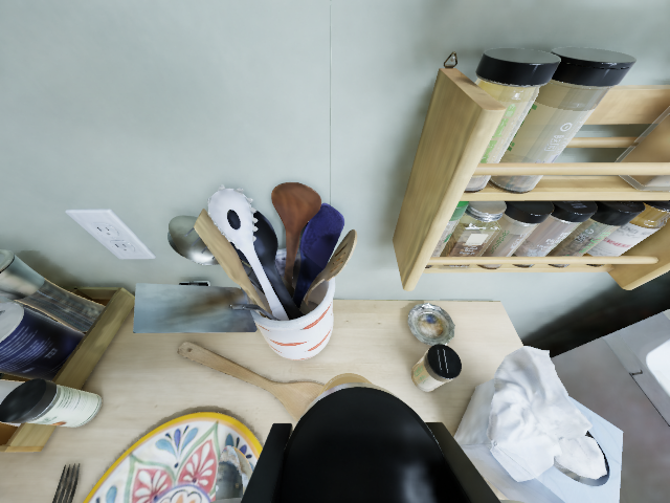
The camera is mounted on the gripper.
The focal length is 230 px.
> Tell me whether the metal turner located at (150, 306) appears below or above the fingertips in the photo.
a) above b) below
a) above
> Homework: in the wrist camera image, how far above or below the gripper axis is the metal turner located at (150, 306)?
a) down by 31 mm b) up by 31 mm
b) up by 31 mm
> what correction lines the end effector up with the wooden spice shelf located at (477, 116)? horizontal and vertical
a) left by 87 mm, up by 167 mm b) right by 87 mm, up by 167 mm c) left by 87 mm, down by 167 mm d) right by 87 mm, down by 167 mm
b) right by 87 mm, up by 167 mm
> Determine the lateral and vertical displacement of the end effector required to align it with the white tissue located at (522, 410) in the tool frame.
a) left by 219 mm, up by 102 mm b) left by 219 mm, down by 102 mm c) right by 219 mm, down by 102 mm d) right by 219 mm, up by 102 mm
c) right by 219 mm, down by 102 mm
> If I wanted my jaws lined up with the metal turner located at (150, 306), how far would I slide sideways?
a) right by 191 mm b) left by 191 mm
b) left by 191 mm
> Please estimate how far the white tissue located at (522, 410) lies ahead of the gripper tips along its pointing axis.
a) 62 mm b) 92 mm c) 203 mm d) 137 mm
c) 203 mm
